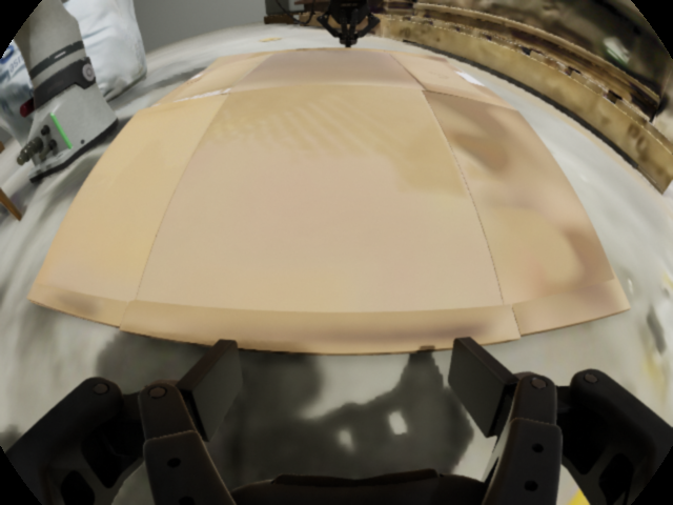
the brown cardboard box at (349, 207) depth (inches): 6.2
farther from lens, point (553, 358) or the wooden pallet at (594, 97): wooden pallet at (594, 97)
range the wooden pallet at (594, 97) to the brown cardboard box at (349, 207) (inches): 26.9
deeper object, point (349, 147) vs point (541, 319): point (349, 147)
